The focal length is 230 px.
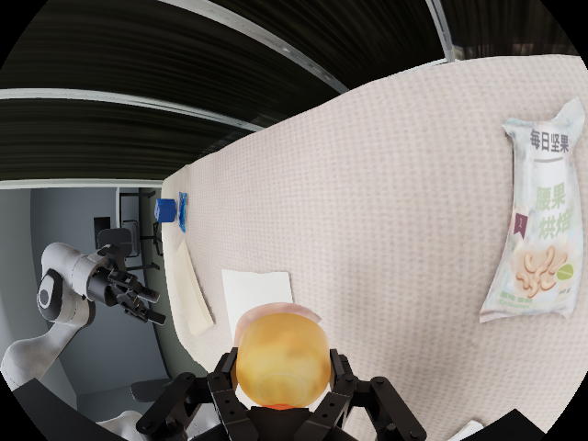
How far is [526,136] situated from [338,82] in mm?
979

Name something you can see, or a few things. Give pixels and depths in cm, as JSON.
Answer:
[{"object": "orange pudding cup", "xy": [301, 352], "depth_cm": 12.6}, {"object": "blue cube", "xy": [167, 212], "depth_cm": 67.4}, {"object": "cream paper", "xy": [183, 283], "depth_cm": 69.2}]

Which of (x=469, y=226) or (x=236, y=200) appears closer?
(x=469, y=226)

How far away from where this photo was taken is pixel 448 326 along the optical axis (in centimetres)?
19.1

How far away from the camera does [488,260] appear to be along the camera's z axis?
0.544ft

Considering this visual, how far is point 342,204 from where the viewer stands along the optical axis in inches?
11.15

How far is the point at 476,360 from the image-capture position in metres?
0.161

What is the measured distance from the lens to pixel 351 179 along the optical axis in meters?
0.273

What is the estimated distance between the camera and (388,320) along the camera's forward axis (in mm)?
242

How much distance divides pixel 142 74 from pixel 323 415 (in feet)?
3.352

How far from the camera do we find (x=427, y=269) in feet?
0.694

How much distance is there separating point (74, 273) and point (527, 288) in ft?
2.181

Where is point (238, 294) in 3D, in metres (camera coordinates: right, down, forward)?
(-0.117, 0.155, 0.451)

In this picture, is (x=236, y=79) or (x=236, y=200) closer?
(x=236, y=200)

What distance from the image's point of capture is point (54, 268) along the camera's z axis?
0.916 ft

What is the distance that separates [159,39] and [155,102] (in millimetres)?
349

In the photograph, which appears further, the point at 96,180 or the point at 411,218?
the point at 96,180

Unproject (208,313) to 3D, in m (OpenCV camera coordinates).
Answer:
(-0.240, 0.261, 0.569)
